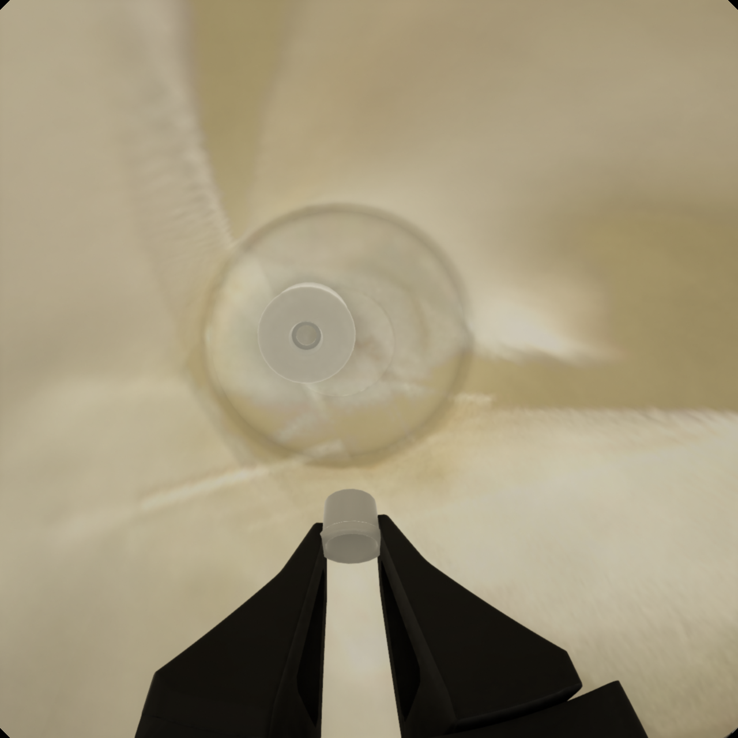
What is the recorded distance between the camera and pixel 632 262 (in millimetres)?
84

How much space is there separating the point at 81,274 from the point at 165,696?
4.06 inches

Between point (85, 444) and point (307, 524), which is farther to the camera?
point (307, 524)

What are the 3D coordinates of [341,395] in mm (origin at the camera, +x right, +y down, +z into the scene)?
(-20, 20, 259)

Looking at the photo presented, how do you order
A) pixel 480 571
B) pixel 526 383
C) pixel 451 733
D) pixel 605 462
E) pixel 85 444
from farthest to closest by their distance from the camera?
pixel 526 383 → pixel 480 571 → pixel 605 462 → pixel 85 444 → pixel 451 733

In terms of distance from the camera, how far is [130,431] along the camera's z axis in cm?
13.2

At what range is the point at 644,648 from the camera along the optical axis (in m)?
0.07

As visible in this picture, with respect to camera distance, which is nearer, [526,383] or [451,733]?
[451,733]

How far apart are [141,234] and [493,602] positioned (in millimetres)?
205

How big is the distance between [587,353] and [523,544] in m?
0.09

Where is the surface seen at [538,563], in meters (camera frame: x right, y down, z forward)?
(0.077, 0.088, 0.132)

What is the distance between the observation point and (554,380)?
16.0cm

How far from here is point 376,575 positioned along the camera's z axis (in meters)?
0.17

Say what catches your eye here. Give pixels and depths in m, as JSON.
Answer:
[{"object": "translucent cylinder", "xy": [351, 517], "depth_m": 0.094}, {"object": "white cap", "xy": [285, 312], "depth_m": 0.190}]

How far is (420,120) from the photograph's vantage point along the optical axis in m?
0.08

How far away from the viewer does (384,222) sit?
0.23m

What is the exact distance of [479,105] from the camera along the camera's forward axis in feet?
0.22

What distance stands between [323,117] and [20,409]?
120mm
